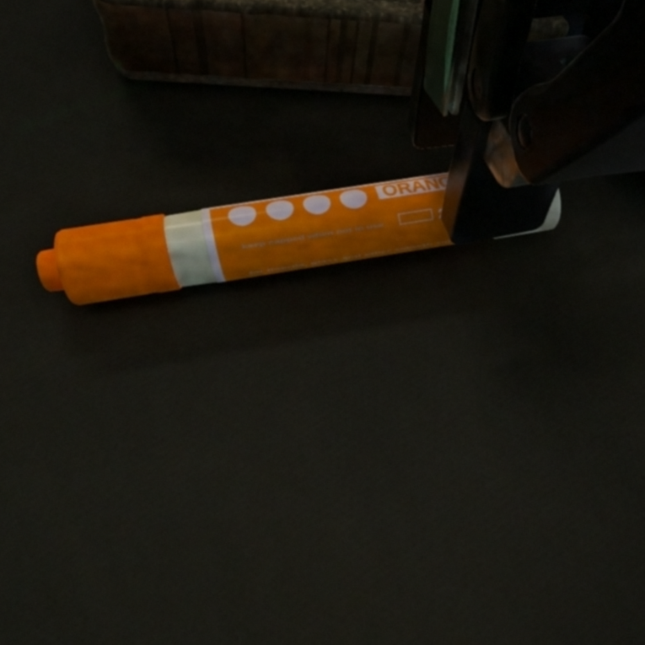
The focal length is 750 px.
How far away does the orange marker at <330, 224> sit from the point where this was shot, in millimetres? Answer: Estimated at 173 mm.
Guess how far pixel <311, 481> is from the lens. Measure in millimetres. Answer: It's 163 mm away.
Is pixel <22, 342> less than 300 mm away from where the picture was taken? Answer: yes
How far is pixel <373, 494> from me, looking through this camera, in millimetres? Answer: 162 mm from the camera.
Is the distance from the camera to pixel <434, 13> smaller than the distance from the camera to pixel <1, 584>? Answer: yes
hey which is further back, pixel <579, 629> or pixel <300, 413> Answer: That's pixel <300, 413>.
